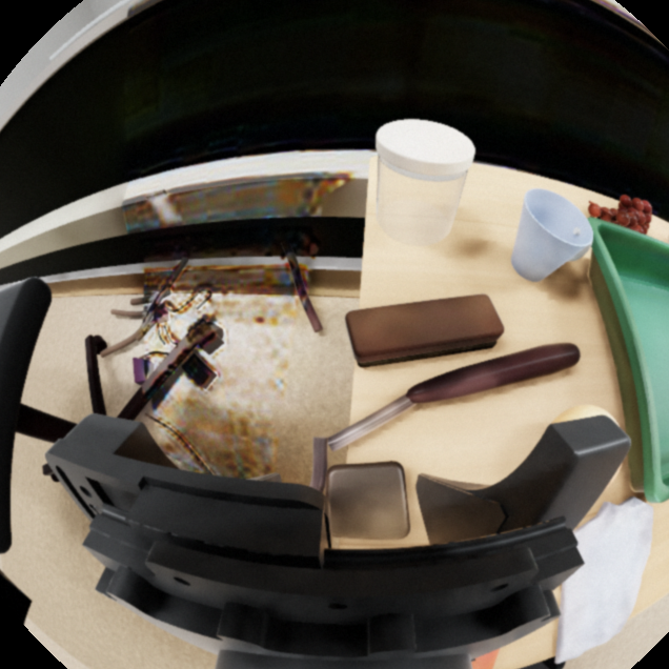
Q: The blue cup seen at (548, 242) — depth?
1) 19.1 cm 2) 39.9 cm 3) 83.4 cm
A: 1)
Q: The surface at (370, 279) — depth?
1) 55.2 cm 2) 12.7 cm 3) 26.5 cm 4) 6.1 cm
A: 3)
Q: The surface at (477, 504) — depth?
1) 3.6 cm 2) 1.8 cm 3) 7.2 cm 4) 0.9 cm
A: 3)
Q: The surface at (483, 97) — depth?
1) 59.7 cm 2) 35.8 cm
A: 2)
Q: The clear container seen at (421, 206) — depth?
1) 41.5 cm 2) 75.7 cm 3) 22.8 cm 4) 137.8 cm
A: 3)
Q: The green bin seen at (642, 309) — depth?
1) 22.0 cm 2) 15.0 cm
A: 1)
